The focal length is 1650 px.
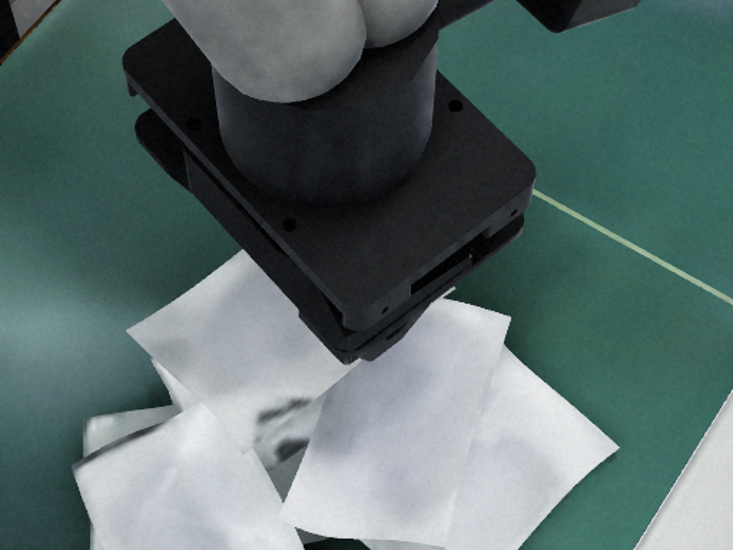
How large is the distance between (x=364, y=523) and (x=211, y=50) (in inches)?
8.60

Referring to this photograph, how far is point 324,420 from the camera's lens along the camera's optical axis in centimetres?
55.8

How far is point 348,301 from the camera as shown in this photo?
1.353 ft

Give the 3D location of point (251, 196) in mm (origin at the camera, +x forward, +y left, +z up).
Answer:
(426, 30, 20)

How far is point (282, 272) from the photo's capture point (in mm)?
441

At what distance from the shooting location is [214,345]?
510 mm

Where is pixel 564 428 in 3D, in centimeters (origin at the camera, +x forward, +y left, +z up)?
(57.6, -6.9, -5.4)

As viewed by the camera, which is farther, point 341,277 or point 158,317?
point 158,317

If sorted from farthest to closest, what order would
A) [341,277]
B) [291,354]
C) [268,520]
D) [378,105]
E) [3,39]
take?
[3,39]
[268,520]
[291,354]
[341,277]
[378,105]

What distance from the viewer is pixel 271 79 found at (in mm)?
376

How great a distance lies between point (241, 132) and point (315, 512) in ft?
0.58

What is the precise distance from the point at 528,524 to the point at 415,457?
4.7 cm

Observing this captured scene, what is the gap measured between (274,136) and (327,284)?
1.60 inches

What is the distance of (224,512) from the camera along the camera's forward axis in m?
0.54

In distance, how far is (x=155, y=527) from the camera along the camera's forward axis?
1.765 feet

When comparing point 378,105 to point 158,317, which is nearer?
point 378,105

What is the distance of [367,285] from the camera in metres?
0.41
